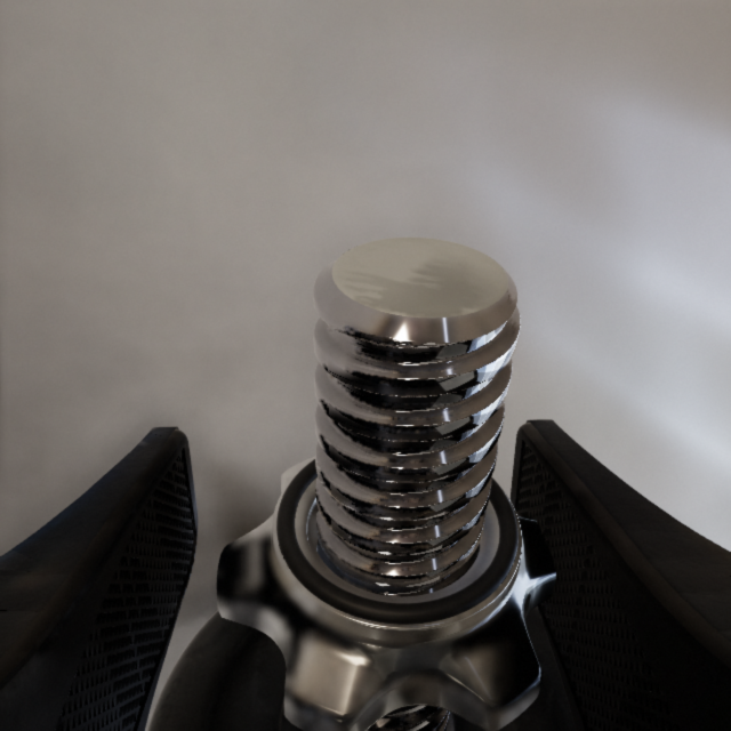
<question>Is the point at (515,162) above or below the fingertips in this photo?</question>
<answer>In the photo, the point at (515,162) is above the fingertips.</answer>
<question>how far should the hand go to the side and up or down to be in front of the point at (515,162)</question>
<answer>3.4cm right and 4.6cm up.</answer>
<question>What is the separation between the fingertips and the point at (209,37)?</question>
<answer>7.3cm.</answer>
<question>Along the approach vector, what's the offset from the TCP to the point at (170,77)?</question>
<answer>I'd say 0.7cm.</answer>
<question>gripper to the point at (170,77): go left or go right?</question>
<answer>Pretty sure it's left.</answer>
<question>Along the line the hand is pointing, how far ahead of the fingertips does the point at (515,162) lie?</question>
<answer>Roughly 4.1cm.</answer>
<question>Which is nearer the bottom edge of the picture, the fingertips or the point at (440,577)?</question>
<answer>The point at (440,577) is nearer the bottom of the picture than the fingertips.</answer>
